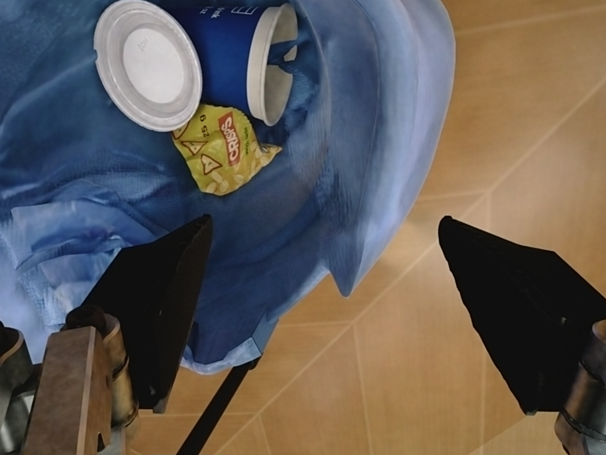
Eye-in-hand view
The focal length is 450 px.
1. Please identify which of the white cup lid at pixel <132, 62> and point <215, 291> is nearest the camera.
point <215, 291>
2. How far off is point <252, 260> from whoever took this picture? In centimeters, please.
Close to 27.1 centimeters.
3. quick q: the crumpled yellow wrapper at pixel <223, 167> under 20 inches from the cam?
Yes.
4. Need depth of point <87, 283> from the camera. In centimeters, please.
Roughly 24.9 centimeters.
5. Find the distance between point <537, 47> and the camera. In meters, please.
Around 0.361 meters.
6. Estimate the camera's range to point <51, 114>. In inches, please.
Looks like 11.5 inches.
